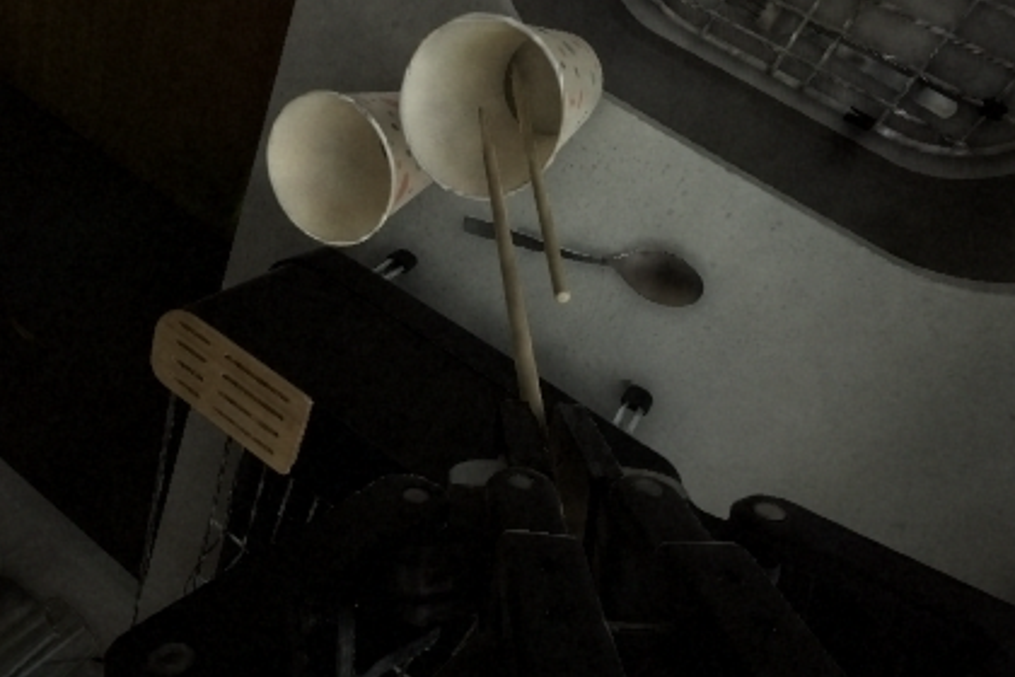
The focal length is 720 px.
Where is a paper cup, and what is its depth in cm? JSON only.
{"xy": [373, 170], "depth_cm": 49.8}
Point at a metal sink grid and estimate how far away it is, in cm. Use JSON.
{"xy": [999, 110], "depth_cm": 50.1}
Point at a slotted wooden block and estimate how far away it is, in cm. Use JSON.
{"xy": [240, 409], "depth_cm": 40.7}
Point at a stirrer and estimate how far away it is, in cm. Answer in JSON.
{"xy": [523, 342], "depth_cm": 18.9}
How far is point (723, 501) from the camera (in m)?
0.491
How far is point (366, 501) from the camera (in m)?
0.115
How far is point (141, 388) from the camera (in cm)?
136.8
